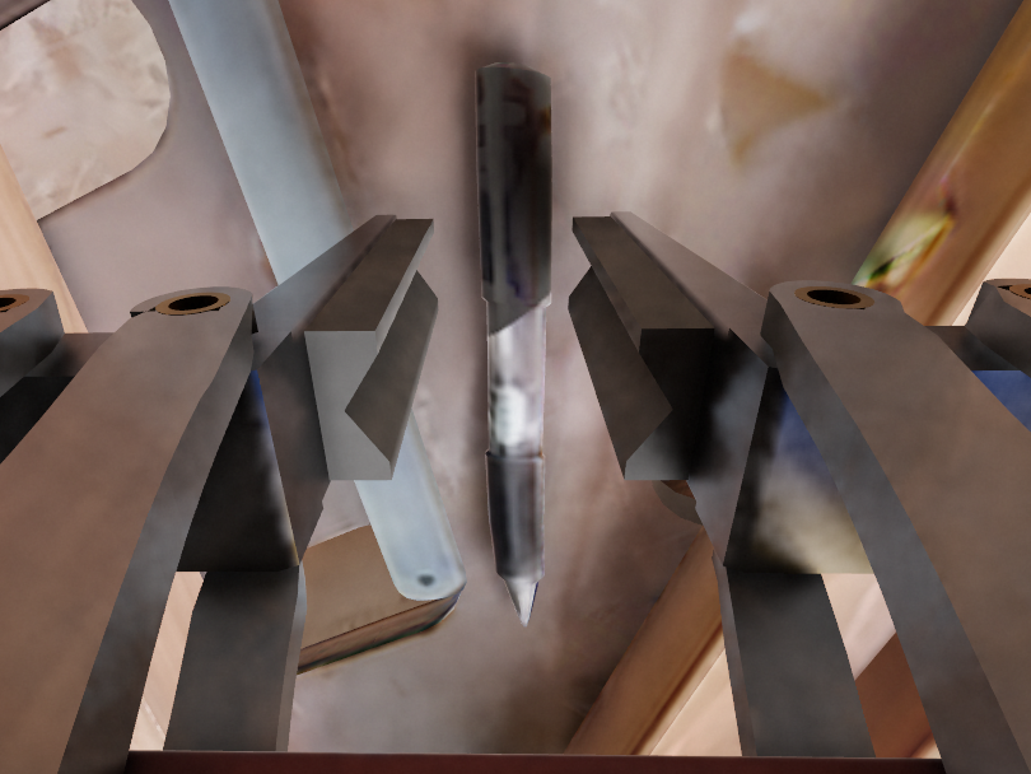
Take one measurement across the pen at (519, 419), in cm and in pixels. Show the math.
Real span ~ 14.1 cm
Opposite edges: (512, 62), (523, 624)
Span in the image = sqrt((523 - 512)**2 + (624 - 62)**2) = 562 px
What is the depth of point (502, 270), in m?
0.12
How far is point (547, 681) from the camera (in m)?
0.18
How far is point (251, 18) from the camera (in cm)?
11.6
